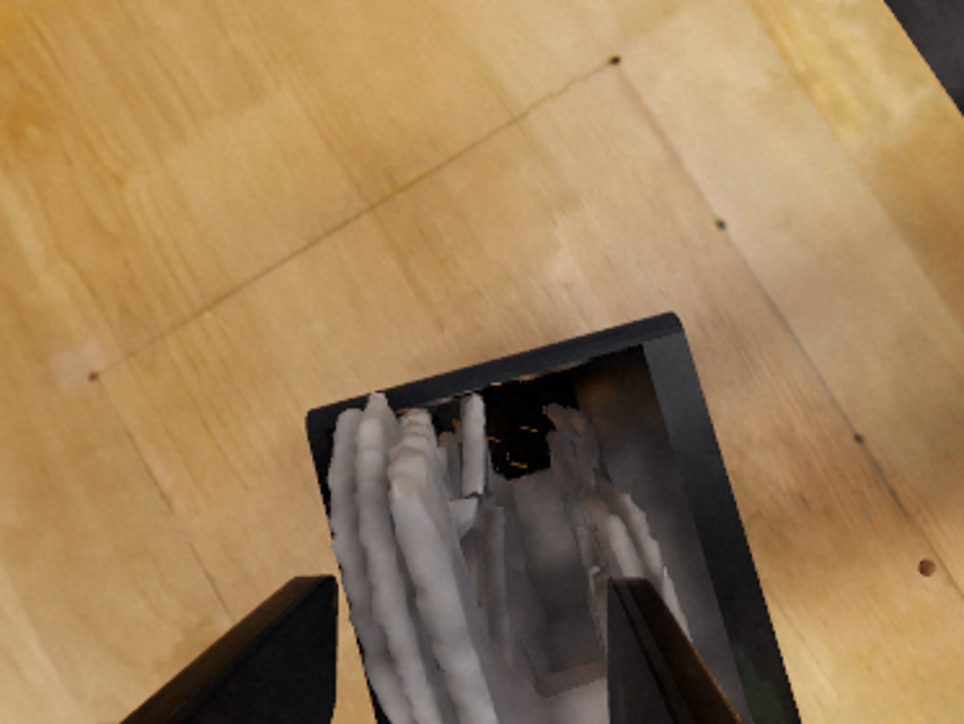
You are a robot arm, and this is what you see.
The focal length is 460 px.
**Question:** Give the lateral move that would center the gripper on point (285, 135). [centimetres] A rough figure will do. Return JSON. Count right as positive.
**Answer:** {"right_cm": -11}

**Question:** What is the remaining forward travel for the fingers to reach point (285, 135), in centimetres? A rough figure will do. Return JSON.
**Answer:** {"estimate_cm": 15}

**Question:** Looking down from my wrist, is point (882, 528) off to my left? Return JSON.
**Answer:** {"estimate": false}

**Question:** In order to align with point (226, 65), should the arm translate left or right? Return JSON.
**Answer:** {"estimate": "left"}

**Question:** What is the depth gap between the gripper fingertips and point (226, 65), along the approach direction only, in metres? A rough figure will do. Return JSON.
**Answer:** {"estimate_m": 0.15}

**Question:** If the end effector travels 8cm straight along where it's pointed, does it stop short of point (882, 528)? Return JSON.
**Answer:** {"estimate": true}

